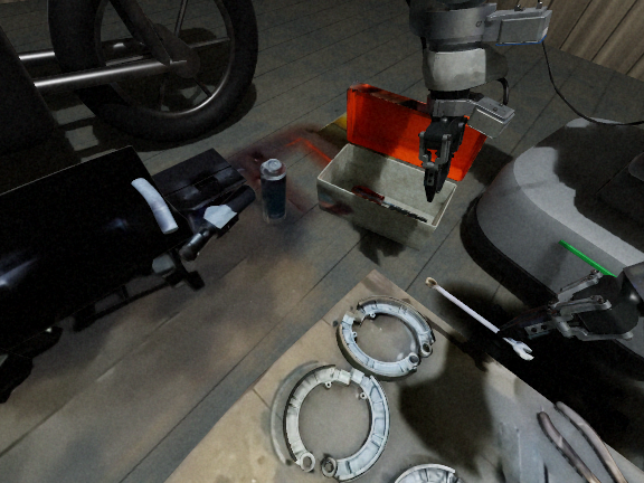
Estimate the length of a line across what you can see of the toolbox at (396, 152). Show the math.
Real size ≈ 35.1 cm
Opposite edges: (370, 230), (414, 99)
Size in pixels = √((414 − 370)² + (230 − 99)²) = 138 px
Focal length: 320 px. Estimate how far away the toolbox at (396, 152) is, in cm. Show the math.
Distance = focal length × real size / size in pixels = 320 × 35.1 / 138 = 81.4 cm
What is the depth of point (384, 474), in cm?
38.5
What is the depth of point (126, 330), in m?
0.709
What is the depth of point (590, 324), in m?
0.310
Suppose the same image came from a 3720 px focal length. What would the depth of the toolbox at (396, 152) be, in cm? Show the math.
Distance = focal length × real size / size in pixels = 3720 × 35.1 / 138 = 946.2 cm
